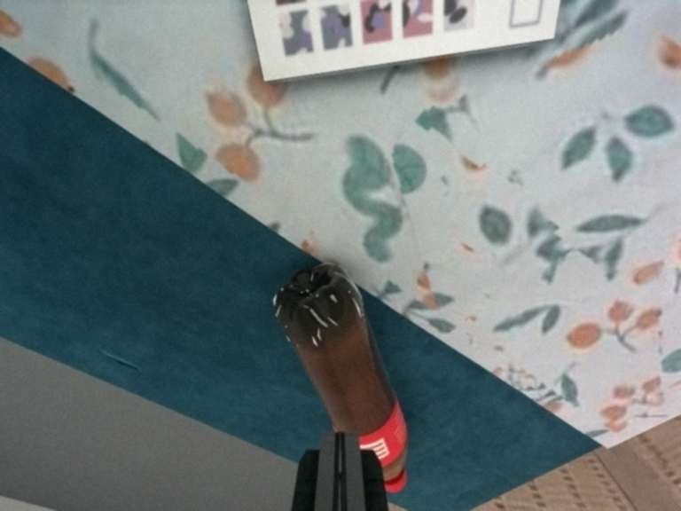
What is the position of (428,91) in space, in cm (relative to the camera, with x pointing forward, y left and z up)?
(16.7, -5.0, 9.3)

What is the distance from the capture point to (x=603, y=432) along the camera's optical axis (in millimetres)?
314

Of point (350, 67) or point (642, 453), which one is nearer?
point (350, 67)

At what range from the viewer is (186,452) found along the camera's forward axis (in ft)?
5.155

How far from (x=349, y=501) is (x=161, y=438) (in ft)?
6.283

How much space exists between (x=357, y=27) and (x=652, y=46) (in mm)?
160

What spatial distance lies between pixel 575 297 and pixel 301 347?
0.217m

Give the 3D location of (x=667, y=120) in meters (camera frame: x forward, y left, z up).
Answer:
(0.173, -0.193, 0.080)

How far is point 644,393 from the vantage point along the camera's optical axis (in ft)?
0.933

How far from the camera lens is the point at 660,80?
0.164 m

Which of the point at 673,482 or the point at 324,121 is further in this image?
the point at 673,482

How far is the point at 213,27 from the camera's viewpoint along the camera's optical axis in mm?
152

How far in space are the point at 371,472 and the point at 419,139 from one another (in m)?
0.168

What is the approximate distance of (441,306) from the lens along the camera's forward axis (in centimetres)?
23.5

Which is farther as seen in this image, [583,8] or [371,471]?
[583,8]

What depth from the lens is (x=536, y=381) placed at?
0.277 meters

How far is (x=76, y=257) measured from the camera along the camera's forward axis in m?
0.217

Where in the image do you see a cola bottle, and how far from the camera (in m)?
(310, 296), 0.176 m
